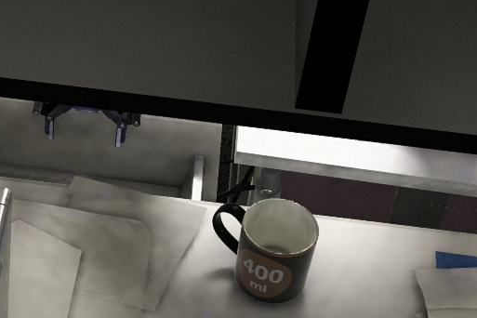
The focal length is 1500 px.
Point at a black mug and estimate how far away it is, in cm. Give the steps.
Pixel: (265, 262)
Edges: (262, 200), (273, 303)
Apparent span = √((273 - 262)² + (303 - 200)²) = 104 px
True span ≈ 12.3 cm
Distance = focal length · true span / apparent span = 1500 · 12.3 / 104 = 177.4 cm
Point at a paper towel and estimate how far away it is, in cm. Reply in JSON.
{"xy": [114, 240], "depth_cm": 181.7}
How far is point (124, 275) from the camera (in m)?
1.781
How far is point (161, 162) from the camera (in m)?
2.159
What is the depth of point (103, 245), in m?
1.810
